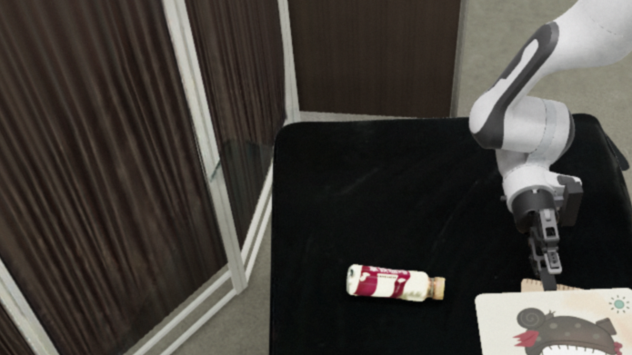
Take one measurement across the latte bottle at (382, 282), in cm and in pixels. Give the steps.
Real span ≈ 15.7 cm
Opposite edges: (346, 279), (433, 287)
Span in pixels = √((433 − 346)² + (287 − 279)²) = 87 px
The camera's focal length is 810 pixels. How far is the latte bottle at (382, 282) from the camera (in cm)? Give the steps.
Distance from the camera = focal length × real span / span in pixels = 810 × 15.7 / 87 = 146.2 cm
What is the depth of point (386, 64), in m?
2.424
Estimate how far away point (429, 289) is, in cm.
145.9
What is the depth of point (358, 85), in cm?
249.2
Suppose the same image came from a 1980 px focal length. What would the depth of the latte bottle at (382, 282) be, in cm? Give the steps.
Distance from the camera = focal length × real span / span in pixels = 1980 × 15.7 / 87 = 357.3 cm
